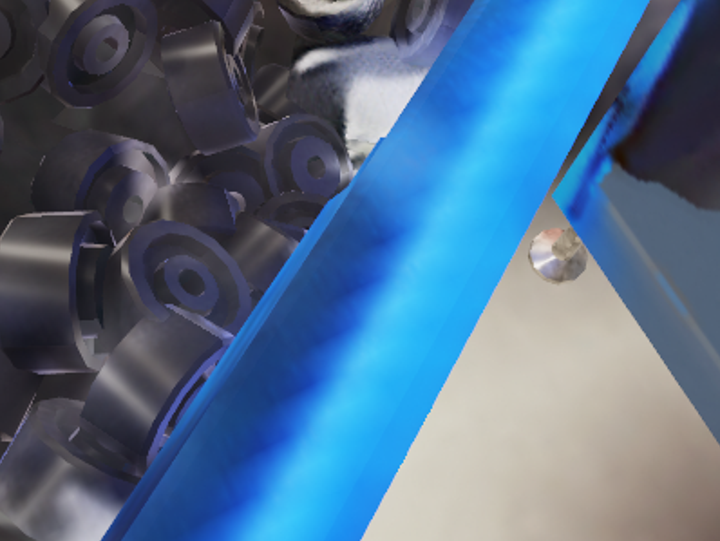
Q: Compute the norm of the vector from the spot at [55, 194] to the blue parts bin near [326, 464]. Use cm. Leave out the unit.
A: 9.8
Q: So how far away from us is the spot at [375, 234] in this picture? Use cm. Leave out the unit.
A: 8.0
Q: What's the camera depth reading for the spot at [78, 409]? Use cm. Leave out the unit.
A: 13.1
Q: Quick one: the spot at [55, 194] or the blue parts bin near [326, 464], which is farther out from the camera?
A: spot at [55, 194]
Q: What's the depth to the spot at [167, 145]? Use cm. Leave out the unit.
A: 18.0
Q: camera to the spot at [467, 243] distance pls
Use cm. Leave out the unit.
A: 8.1
Q: Need depth of the spot at [228, 525] from the camera. Use cm. Leave out the unit.
A: 6.9
